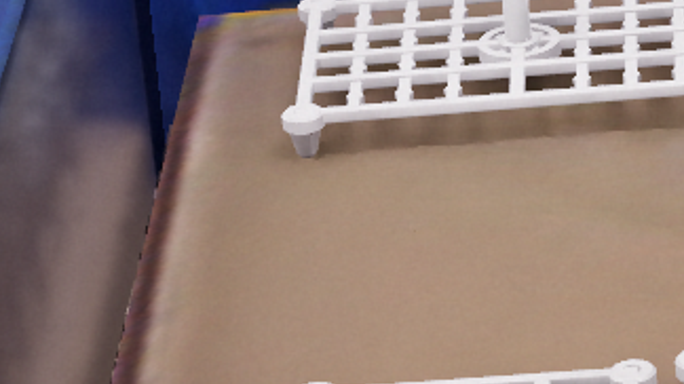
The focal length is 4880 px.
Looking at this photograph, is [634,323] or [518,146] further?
[518,146]

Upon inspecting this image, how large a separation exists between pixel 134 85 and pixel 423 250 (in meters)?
0.143

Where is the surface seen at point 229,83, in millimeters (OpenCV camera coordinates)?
(-24, -23, 1052)

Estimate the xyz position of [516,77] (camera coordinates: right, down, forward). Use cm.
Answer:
(3.6, -2.4, 101.4)

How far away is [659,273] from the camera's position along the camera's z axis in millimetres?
946

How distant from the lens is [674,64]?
1017mm

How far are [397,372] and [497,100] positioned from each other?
0.337ft

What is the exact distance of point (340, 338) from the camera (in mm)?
935

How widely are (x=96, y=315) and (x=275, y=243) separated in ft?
0.169

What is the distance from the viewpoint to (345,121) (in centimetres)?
100.9

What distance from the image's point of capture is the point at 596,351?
3.013ft

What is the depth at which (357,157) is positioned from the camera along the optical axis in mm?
1010

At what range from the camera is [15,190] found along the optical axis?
3.002 feet

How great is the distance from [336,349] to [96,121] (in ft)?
0.385

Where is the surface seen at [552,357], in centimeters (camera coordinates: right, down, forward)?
(4.0, 3.1, 91.8)

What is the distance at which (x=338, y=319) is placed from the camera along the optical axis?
3.092ft

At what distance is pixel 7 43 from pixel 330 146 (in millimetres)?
109

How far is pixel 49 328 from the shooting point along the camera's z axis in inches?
37.22

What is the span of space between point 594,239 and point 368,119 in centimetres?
6.8
